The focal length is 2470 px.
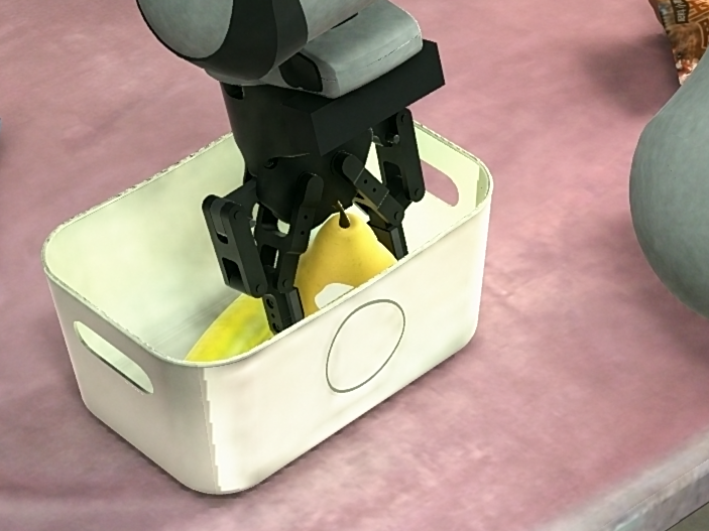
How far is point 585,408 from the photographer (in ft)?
4.67

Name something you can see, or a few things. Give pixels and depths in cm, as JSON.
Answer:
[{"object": "white basket", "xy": [202, 419], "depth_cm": 133.1}]

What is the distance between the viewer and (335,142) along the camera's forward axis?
1286mm

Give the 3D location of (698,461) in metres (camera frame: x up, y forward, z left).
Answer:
(-0.110, 1.388, -0.193)

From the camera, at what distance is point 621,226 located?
155.1 centimetres

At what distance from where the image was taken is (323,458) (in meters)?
1.40

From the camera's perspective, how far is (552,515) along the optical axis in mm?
1358

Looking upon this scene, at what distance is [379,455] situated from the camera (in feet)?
4.60

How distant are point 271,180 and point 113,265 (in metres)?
0.14

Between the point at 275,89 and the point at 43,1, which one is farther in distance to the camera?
the point at 43,1

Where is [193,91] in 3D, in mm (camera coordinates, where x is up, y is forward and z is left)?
(119, 1686, 110)

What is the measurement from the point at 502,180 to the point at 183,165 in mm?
245

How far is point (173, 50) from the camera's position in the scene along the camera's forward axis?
3.907ft

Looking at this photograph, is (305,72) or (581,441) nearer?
(305,72)

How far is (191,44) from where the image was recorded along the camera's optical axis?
117.4 centimetres

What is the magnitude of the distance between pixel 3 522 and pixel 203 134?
0.37 meters

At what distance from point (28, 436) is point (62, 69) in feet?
1.22

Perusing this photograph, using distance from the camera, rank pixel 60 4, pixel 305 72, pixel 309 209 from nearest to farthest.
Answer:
pixel 305 72, pixel 309 209, pixel 60 4
